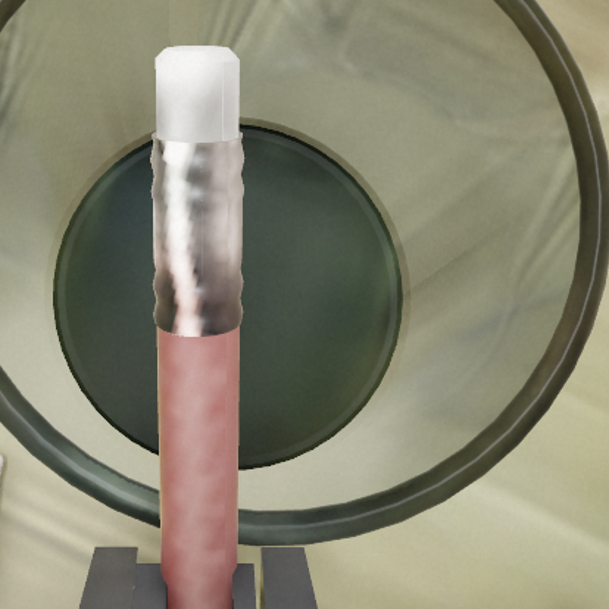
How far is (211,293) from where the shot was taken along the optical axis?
7.6 cm

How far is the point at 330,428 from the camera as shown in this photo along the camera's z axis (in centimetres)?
21.6

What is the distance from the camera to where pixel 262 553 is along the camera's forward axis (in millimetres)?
91

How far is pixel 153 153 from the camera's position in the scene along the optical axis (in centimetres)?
7.4

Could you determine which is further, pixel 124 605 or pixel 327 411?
pixel 327 411

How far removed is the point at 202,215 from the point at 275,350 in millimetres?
144

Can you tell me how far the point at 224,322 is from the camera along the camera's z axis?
0.254ft

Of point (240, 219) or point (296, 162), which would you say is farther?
point (296, 162)

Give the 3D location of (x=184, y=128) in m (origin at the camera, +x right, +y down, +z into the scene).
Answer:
(-0.009, -0.014, 0.071)

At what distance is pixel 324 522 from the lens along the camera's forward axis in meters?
0.12

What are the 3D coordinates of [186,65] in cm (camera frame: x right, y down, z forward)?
(-0.9, -1.8, 7.0)

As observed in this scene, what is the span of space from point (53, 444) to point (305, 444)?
0.349 ft

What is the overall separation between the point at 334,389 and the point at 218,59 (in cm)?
15.2

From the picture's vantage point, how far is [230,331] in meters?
0.08

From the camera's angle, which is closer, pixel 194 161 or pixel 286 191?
pixel 194 161

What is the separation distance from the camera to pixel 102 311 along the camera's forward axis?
0.698 ft

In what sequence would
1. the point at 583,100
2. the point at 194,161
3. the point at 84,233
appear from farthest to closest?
the point at 84,233
the point at 583,100
the point at 194,161

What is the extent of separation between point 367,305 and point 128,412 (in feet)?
0.20

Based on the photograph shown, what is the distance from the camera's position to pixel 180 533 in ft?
0.28

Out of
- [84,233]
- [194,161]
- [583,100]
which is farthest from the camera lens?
[84,233]

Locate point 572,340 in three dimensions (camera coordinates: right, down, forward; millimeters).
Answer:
(34, 4, 125)

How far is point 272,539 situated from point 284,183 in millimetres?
121
